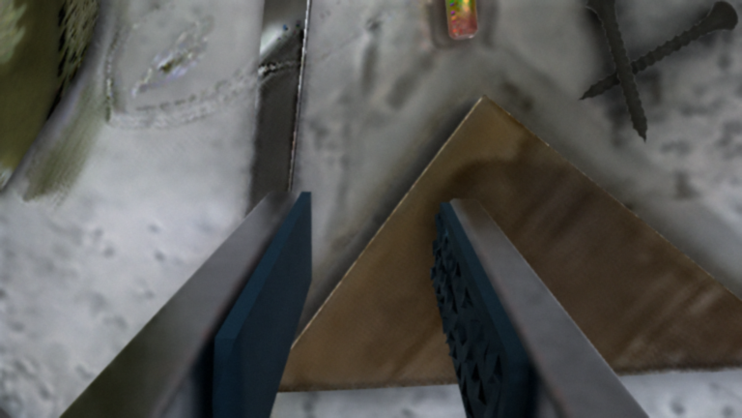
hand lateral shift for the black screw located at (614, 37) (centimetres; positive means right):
5.9
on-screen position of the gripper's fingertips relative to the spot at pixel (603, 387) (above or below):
above
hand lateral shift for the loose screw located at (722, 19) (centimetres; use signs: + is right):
8.3
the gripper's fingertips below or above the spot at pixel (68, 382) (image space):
above
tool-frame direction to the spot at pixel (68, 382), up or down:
down
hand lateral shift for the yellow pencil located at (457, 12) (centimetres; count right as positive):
2.1
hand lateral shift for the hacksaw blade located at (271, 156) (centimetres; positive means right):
-2.9
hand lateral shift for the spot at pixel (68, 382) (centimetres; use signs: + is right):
-10.1
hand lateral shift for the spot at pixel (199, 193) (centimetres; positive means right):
-5.2
